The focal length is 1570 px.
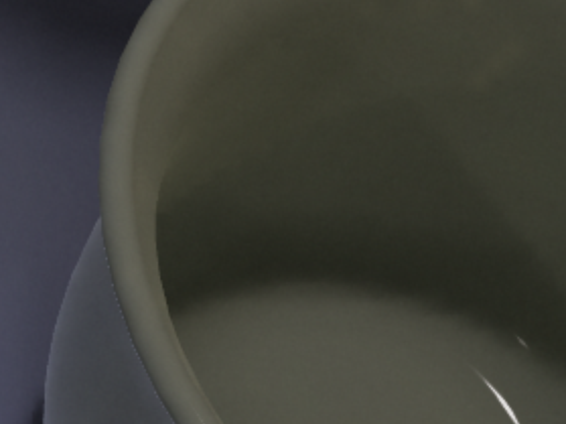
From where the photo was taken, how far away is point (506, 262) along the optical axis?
20.0 cm

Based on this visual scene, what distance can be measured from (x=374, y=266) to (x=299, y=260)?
0.40 inches

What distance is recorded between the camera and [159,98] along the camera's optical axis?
13.8 centimetres

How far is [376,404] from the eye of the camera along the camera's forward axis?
0.195 m

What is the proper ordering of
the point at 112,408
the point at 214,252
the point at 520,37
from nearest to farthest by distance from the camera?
the point at 112,408, the point at 520,37, the point at 214,252

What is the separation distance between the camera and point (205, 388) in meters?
0.189

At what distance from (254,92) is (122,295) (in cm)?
5.1

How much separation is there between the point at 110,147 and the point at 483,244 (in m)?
0.082

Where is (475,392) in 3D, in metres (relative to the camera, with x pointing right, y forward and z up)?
(0.024, 0.200, -0.023)

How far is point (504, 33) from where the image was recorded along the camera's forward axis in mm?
172

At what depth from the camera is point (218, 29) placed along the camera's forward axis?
5.79 inches

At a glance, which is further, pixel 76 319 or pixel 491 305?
pixel 491 305

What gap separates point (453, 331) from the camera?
7.99 inches

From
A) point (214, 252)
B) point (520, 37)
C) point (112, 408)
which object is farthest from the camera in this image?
point (214, 252)

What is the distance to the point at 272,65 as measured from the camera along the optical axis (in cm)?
16.5

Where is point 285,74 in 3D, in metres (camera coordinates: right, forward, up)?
(0.000, 0.169, 0.015)

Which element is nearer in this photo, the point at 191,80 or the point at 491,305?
the point at 191,80

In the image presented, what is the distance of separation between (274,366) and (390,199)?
0.026m

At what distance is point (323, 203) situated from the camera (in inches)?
7.77

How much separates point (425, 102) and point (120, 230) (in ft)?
0.222

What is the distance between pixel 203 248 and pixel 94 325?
0.047m

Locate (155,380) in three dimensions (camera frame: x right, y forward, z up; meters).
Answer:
(-0.010, 0.120, -0.013)

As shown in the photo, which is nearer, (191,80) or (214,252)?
(191,80)
